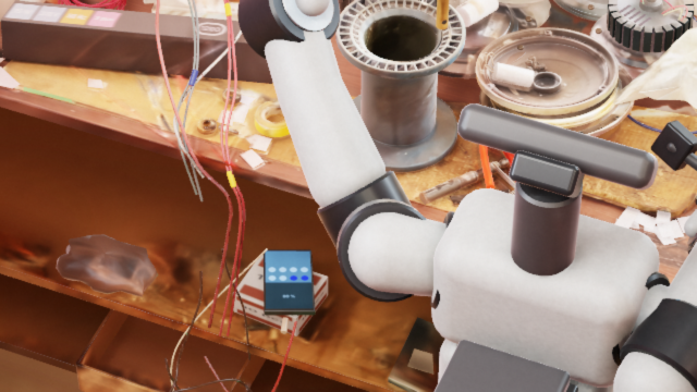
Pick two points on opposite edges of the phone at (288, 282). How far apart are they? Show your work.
Real size ≈ 7.0 cm
Edge pixels: (263, 282), (313, 282)
Apparent size = 313 - 263 = 50 px
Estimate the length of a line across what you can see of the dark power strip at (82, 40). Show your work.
Real size ≈ 7.9 cm
Edge pixels: (80, 65), (85, 6)
Apparent size = √((85 - 80)² + (65 - 6)²) = 59 px
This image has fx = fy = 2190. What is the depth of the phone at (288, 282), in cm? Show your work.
Distance = focal length × real size / apparent size = 2190 × 7.0 / 50 = 306.6 cm
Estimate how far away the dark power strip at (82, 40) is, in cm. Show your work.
Distance = focal length × real size / apparent size = 2190 × 7.9 / 59 = 293.2 cm
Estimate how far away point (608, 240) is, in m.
2.029
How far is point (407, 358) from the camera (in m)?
3.045
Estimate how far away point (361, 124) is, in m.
2.197
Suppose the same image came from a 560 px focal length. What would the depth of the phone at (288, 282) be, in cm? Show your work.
Distance = focal length × real size / apparent size = 560 × 7.0 / 50 = 78.4 cm
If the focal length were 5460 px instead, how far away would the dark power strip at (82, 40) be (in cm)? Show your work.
Distance = focal length × real size / apparent size = 5460 × 7.9 / 59 = 731.1 cm
